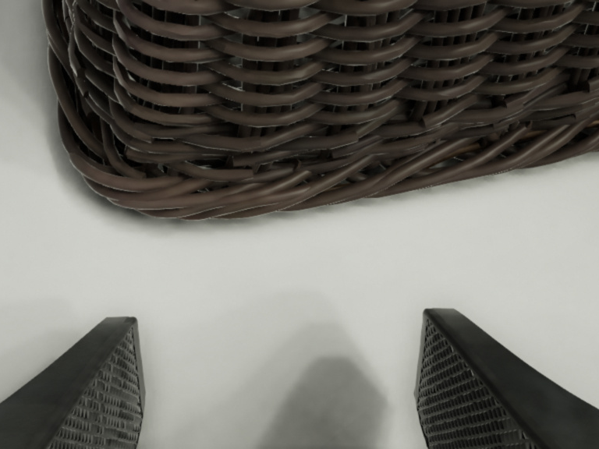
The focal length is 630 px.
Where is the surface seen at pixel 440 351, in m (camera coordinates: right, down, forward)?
(0.025, 0.022, 0.111)

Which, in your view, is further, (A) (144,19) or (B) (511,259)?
(B) (511,259)

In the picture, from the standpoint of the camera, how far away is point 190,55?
0.122 metres

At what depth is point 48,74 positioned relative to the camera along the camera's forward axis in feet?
0.565

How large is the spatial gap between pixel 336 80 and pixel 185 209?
0.045 meters

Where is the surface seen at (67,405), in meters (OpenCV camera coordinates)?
(-0.032, 0.025, 0.086)

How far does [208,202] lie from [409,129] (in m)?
0.050

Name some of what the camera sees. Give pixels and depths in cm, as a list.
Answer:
- dark brown woven basket (145, 152): 14.0 cm

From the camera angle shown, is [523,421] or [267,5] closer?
[523,421]

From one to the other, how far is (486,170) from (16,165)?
12.0 centimetres

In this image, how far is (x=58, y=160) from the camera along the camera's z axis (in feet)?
0.529

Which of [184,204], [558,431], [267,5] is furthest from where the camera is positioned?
[184,204]

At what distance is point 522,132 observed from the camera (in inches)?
6.29

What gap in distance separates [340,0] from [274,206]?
0.166 feet

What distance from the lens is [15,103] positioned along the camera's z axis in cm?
16.8

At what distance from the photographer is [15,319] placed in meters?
0.143

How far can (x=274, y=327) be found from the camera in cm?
14.6

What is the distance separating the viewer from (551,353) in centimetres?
14.7
